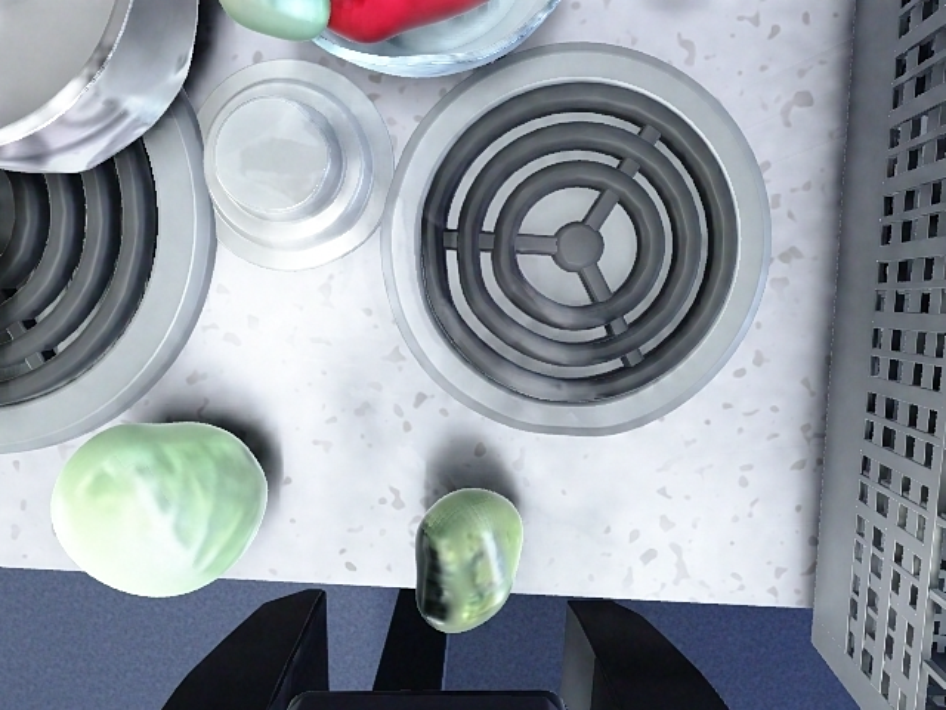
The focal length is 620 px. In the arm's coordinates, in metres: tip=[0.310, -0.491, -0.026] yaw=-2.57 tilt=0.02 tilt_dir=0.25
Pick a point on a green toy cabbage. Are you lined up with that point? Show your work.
Green toy cabbage: at (209, 502)
Where the gripper would land: (457, 564)
Offset right in the picture ≈ -0.067 m
Offset up in the picture ≈ 0.018 m
Picture right, in the arm's axes = (cos(yaw), sin(yaw)) = (cos(-2.57), sin(-2.57)) = (-0.841, -0.541)
Picture up, in the arm's axes = (-sin(yaw), cos(yaw)) = (0.541, -0.841)
Move = offset right × picture right + offset up × picture up = -0.067 × (-0.841, -0.541) + 0.018 × (0.541, -0.841) = (0.066, 0.021) m
Goal = tip + move = (0.310, -0.491) + (0.066, 0.021) = (0.376, -0.470) m
Distance to move = √(0.066² + 0.021²) = 0.069 m
Lined up (within 0.02 m)? 0.069 ≥ 0.02, so no
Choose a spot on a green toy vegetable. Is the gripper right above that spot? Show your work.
Green toy vegetable: at (448, 545)
Where the gripper would land: (457, 564)
Offset right in the picture ≈ -0.002 m
Offset up in the picture ≈ 0.006 m
Picture right, in the arm's axes = (cos(yaw), sin(yaw)) = (cos(-2.57), sin(-2.57)) = (-0.841, -0.541)
Picture up, in the arm's axes = (-sin(yaw), cos(yaw)) = (0.541, -0.841)
Move = offset right × picture right + offset up × picture up = -0.002 × (-0.841, -0.541) + 0.006 × (0.541, -0.841) = (0.005, -0.004) m
Goal = tip + move = (0.310, -0.491) + (0.005, -0.004) = (0.315, -0.495) m
Distance to move = √(0.005² + (-0.004)²) = 0.006 m
Lined up (within 0.02 m)? 0.006 < 0.02, so yes
